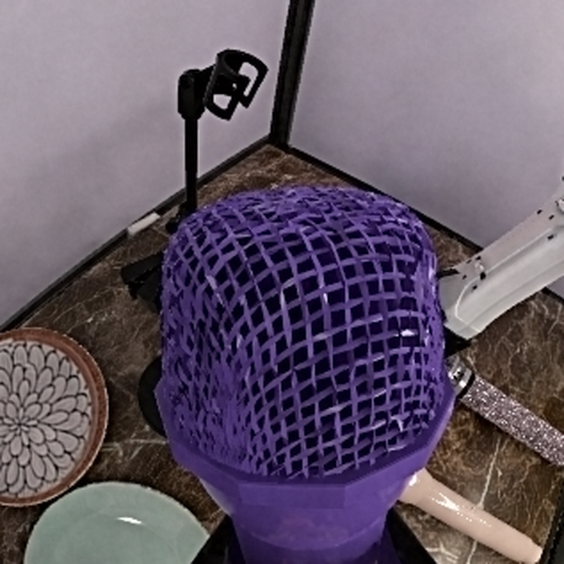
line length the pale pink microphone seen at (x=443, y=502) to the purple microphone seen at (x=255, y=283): 43.0 centimeters
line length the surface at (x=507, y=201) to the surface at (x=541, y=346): 25.9 centimeters
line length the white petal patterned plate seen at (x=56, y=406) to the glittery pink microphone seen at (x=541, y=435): 58.0 centimeters
